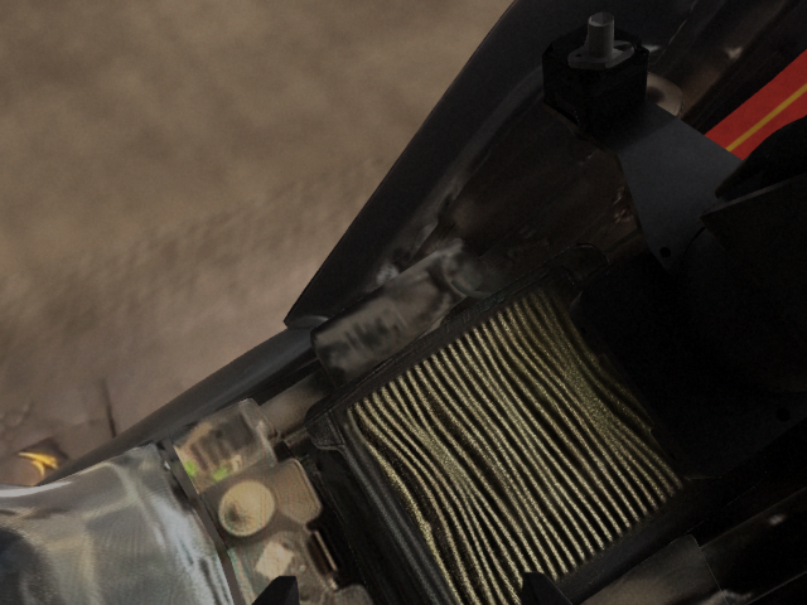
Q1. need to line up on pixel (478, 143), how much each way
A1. 4 cm right, then 3 cm up

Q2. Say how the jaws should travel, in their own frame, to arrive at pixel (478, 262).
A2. 4 cm right, then 3 cm down, then 27 cm forward

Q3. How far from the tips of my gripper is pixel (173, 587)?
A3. roughly 19 cm

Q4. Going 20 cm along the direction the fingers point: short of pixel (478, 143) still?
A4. yes

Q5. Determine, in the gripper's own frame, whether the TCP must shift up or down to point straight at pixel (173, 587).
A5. down

